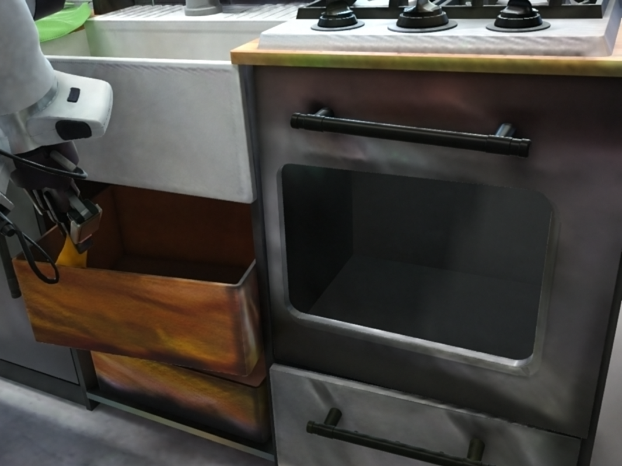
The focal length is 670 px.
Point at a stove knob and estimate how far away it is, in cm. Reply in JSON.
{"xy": [423, 18], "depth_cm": 56.6}
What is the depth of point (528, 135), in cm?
55.2
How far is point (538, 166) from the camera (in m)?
0.559
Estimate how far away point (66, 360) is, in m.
1.022
